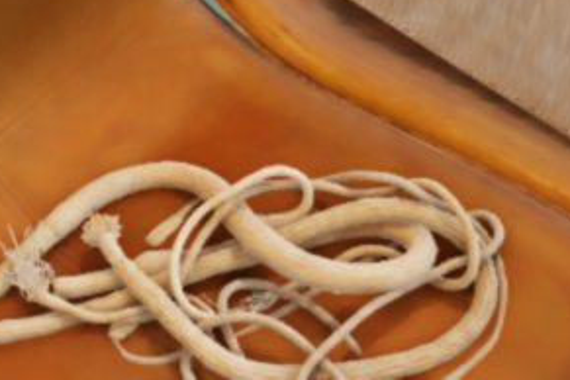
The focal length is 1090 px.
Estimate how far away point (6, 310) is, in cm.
69.9
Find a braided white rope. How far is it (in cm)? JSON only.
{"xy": [138, 292], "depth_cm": 67.2}
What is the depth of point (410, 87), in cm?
78.1
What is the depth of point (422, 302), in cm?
67.7
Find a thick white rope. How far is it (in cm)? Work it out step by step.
Position in the image: (259, 239)
Edge pixels: (229, 240), (432, 264)
Apparent span = √((432 − 229)² + (264 − 240)²) = 204 px
Actual span ≈ 13.0 cm
Distance = focal length × actual span / apparent span = 1090 × 13.0 / 204 = 69.5 cm
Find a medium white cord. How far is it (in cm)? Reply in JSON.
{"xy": [24, 277], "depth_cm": 68.9}
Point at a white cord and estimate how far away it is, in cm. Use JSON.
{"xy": [189, 226], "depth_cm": 68.4}
